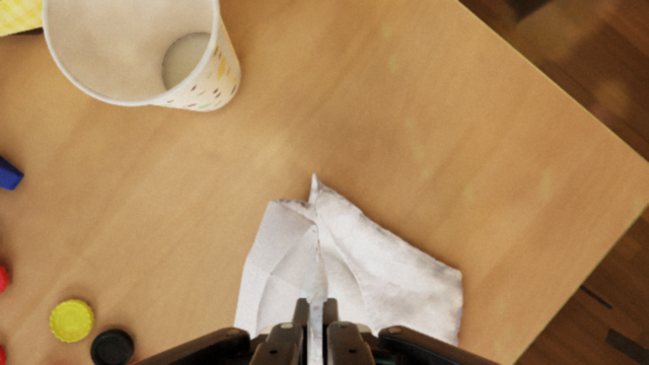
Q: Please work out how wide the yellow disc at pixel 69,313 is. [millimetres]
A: 33
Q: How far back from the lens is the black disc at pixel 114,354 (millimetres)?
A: 296
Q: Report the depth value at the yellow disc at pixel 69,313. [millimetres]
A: 296
